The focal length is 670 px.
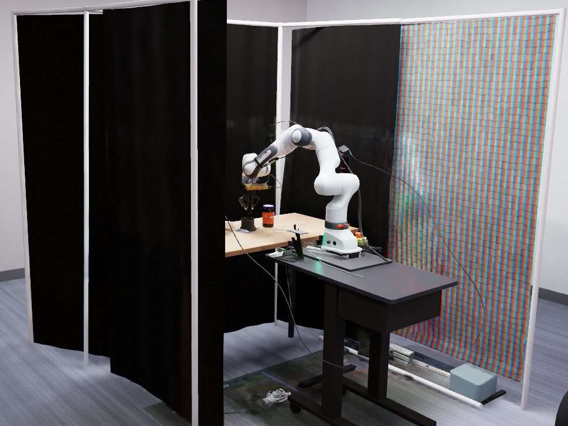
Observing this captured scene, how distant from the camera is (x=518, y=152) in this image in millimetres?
3512

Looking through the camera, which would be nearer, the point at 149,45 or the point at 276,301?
the point at 149,45

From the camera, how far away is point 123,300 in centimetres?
385.0

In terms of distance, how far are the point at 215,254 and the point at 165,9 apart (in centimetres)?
119.4

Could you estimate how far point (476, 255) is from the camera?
12.431 ft

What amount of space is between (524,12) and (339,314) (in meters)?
1.798

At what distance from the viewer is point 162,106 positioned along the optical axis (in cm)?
333.2

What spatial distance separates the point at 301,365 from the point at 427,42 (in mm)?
2092

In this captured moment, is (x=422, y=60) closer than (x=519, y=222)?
No

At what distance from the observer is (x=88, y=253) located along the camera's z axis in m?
3.972

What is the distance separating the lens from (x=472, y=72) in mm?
3676

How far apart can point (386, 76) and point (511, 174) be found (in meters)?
0.983

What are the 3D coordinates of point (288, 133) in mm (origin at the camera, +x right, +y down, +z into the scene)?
(24, -437, 3686)

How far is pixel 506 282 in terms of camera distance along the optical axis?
3.661 meters

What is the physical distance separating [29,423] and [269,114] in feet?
7.903

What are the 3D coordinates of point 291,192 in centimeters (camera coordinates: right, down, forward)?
(5.1, -14.2, 461.3)

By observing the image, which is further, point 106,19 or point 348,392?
point 348,392

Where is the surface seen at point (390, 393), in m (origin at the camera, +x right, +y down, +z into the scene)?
(0.612, 1.033, 3.838)

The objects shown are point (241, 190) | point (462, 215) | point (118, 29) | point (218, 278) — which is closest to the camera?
point (218, 278)

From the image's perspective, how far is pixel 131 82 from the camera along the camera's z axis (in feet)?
11.598

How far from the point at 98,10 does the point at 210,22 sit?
3.155 feet

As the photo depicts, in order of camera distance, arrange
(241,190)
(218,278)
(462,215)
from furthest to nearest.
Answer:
(241,190) > (462,215) > (218,278)

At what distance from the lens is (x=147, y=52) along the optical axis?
339.5cm
